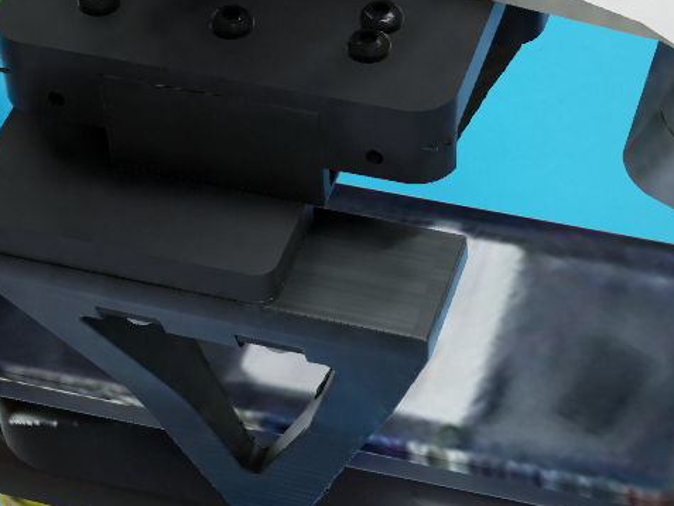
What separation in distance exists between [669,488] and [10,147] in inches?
4.77

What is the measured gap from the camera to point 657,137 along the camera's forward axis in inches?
12.20

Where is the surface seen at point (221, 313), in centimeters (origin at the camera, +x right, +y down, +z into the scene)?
(-1.6, 0.8, 30.4)

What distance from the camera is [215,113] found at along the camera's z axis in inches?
11.74

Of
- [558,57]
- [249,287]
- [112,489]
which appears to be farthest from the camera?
[558,57]

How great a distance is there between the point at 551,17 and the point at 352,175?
0.072 metres

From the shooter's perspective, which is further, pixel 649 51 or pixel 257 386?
pixel 649 51

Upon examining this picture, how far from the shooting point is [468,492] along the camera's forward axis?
0.377 m

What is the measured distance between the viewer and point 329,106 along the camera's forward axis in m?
0.292

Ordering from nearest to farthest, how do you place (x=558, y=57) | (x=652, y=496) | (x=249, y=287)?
(x=249, y=287), (x=652, y=496), (x=558, y=57)

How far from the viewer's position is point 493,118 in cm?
50.8

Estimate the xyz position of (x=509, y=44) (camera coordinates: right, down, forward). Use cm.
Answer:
(2.6, -3.1, 33.5)

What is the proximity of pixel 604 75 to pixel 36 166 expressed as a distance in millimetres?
231

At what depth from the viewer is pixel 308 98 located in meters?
0.292

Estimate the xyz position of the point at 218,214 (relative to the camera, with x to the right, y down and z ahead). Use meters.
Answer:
(-0.016, -0.005, 0.305)

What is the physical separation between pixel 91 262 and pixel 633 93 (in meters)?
0.234

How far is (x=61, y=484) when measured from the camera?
40.7 cm

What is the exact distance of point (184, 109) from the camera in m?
0.299

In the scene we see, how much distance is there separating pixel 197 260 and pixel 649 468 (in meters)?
0.101

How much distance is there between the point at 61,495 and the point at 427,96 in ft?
0.490

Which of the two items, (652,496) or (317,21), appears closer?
(317,21)

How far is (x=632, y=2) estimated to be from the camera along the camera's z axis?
0.977ft
